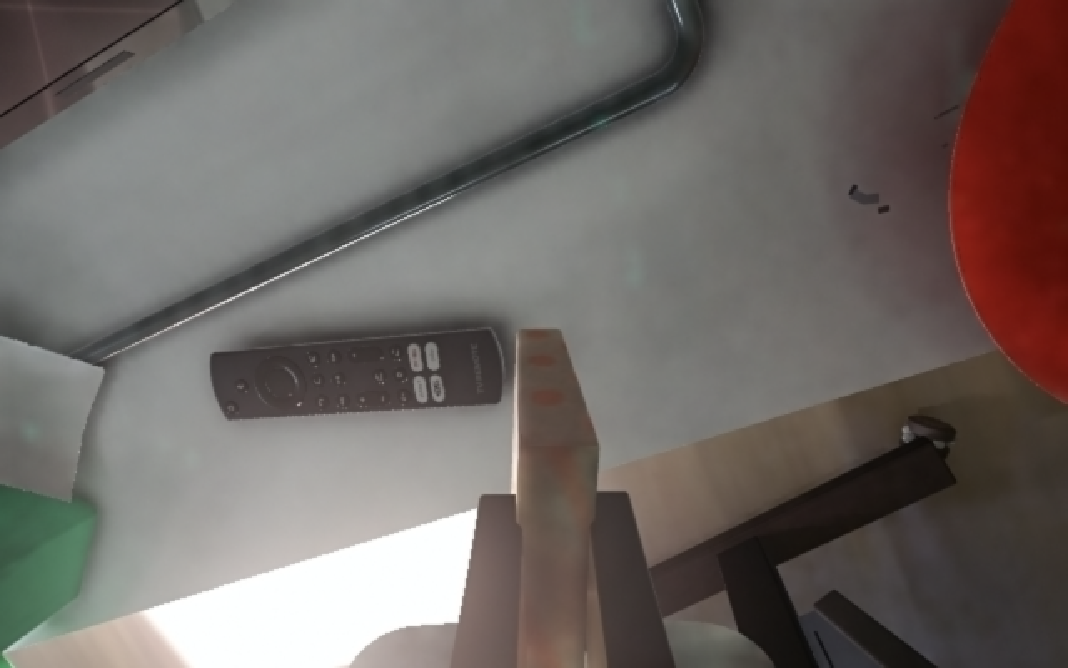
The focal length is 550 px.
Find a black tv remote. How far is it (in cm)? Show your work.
Pixel: (466, 374)
Edge pixels: (354, 339), (360, 412)
Apparent span = √((360 − 354)² + (412 − 339)²) = 73 px
True span ≈ 3.8 cm
Depth = focal length × true span / apparent span = 550 × 3.8 / 73 = 28.6 cm
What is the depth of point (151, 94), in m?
0.28
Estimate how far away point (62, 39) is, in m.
0.20
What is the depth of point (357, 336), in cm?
28.9
